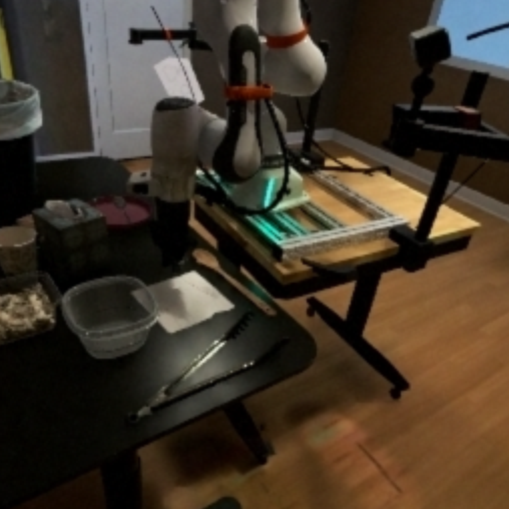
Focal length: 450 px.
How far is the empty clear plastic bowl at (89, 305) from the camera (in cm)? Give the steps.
Real size ≈ 15.5 cm
Edge pixels: (72, 329), (156, 301)
Size in the image = √((156 − 72)² + (329 − 301)²) = 89 px
Distance from the camera = focal length × real size ÷ size in the image = 450 × 15.5 ÷ 89 = 78.4 cm
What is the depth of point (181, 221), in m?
0.916
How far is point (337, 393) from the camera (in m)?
1.803
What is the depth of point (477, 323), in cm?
230.6
